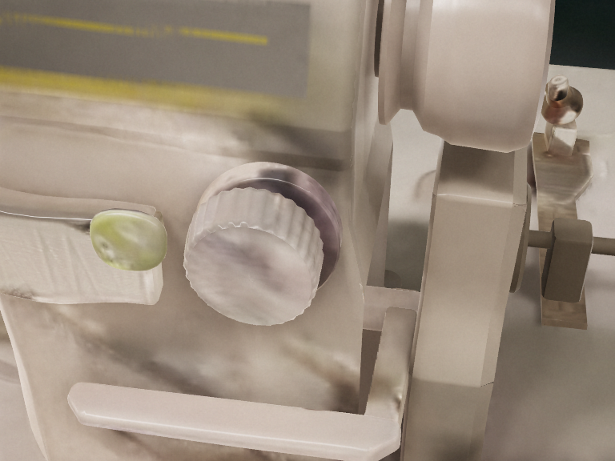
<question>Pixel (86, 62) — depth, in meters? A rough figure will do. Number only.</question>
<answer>0.29</answer>
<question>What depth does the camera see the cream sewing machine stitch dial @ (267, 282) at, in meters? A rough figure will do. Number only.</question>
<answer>0.30</answer>
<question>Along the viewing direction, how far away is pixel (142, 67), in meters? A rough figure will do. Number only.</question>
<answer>0.29</answer>
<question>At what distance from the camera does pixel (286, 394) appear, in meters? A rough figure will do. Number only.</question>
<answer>0.36</answer>
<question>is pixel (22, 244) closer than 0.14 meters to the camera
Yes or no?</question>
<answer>No.</answer>
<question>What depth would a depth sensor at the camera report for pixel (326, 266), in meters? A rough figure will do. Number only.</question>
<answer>0.32</answer>
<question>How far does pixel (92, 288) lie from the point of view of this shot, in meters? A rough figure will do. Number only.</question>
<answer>0.33</answer>
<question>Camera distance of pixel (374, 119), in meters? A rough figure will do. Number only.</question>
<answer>0.36</answer>
